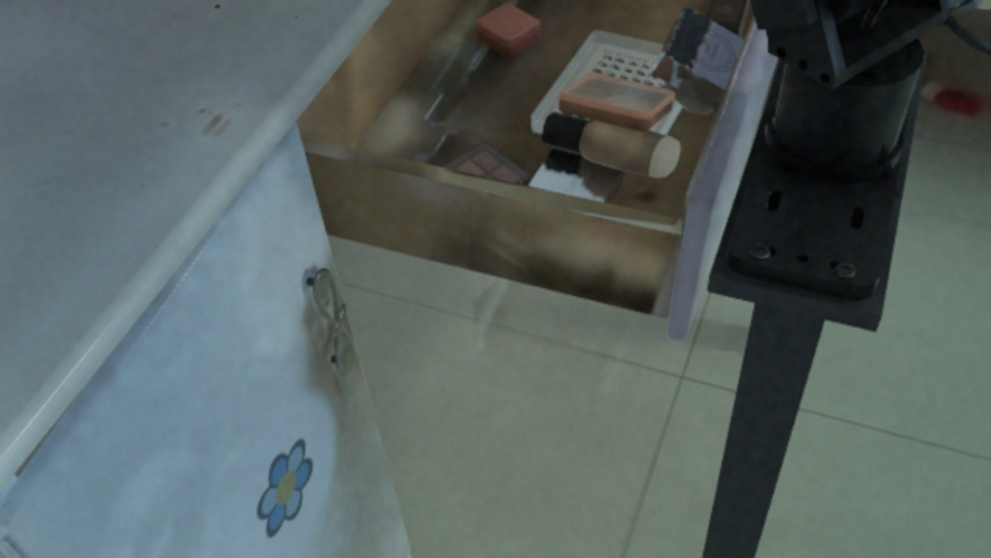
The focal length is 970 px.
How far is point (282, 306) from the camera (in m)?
0.662
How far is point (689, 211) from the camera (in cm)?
56.9
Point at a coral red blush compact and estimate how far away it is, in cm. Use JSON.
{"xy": [496, 30], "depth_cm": 85.6}
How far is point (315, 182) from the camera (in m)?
0.690
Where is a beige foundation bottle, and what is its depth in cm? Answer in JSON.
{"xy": [649, 151], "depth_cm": 69.7}
